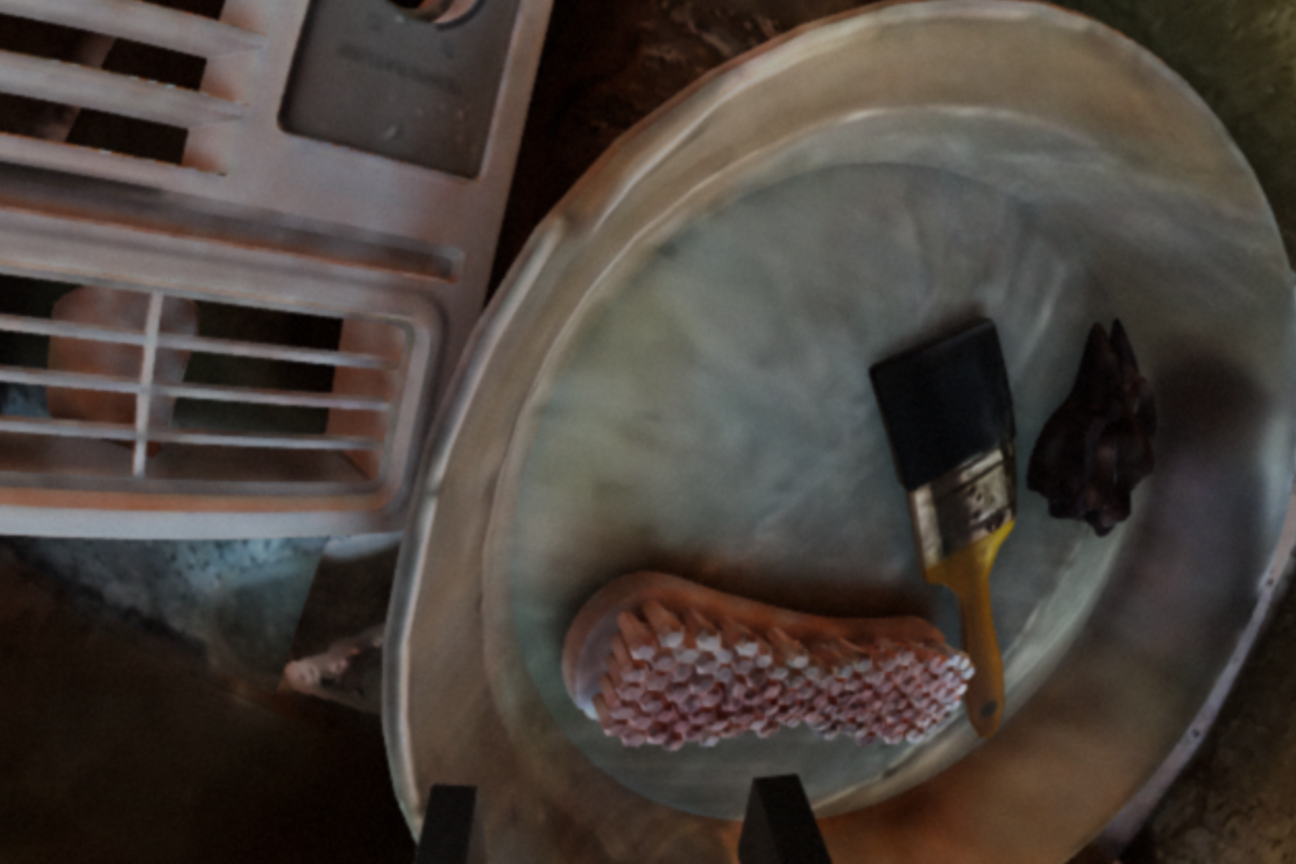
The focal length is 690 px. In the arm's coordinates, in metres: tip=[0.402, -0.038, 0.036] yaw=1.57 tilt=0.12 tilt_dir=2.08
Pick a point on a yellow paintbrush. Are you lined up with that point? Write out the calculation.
Yellow paintbrush: at (962, 375)
Spot straight below the gripper: (554, 554)
Offset right in the picture ≈ 0.148 m
Offset up in the picture ≈ 0.061 m
Picture right, in the arm's axes = (cos(yaw), sin(yaw)) = (cos(1.57), sin(1.57)) = (0.001, 1.000)
Picture up, in the arm's axes = (-sin(yaw), cos(yaw)) = (-1.000, 0.001)
Move = offset right × picture right + offset up × picture up = 0.148 × (0.001, 1.000) + 0.061 × (-1.000, 0.001) = (-0.061, 0.148) m
Target = tip + move = (0.402, -0.038) + (-0.061, 0.148) = (0.341, 0.110) m
Length of the move = √((-0.061)² + 0.148²) = 0.160 m
Lined up (within 0.02 m)? 0.160 ≥ 0.02, so no
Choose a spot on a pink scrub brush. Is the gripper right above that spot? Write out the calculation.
Pink scrub brush: at (670, 679)
Spot straight below the gripper: (554, 554)
Offset right in the picture ≈ 0.034 m
Offset up in the picture ≈ -0.033 m
Picture right, in the arm's axes = (cos(yaw), sin(yaw)) = (cos(1.57), sin(1.57)) = (0.001, 1.000)
Picture up, in the arm's axes = (-sin(yaw), cos(yaw)) = (-1.000, 0.001)
Move = offset right × picture right + offset up × picture up = 0.034 × (0.001, 1.000) + (-0.033) × (-1.000, 0.001) = (0.033, 0.034) m
Target = tip + move = (0.402, -0.038) + (0.033, 0.034) = (0.435, -0.004) m
Length of the move = √(0.033² + 0.034²) = 0.047 m
Lined up (within 0.02 m)? 0.047 ≥ 0.02, so no
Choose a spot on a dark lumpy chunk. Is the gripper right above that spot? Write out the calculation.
Dark lumpy chunk: at (1088, 488)
Spot straight below the gripper: (554, 554)
Offset right in the picture ≈ 0.211 m
Offset up in the picture ≈ 0.016 m
Picture right, in the arm's axes = (cos(yaw), sin(yaw)) = (cos(1.57), sin(1.57)) = (0.001, 1.000)
Picture up, in the arm's axes = (-sin(yaw), cos(yaw)) = (-1.000, 0.001)
Move = offset right × picture right + offset up × picture up = 0.211 × (0.001, 1.000) + 0.016 × (-1.000, 0.001) = (-0.016, 0.211) m
Target = tip + move = (0.402, -0.038) + (-0.016, 0.211) = (0.386, 0.173) m
Length of the move = √((-0.016)² + 0.211²) = 0.212 m
Lined up (within 0.02 m)? 0.212 ≥ 0.02, so no
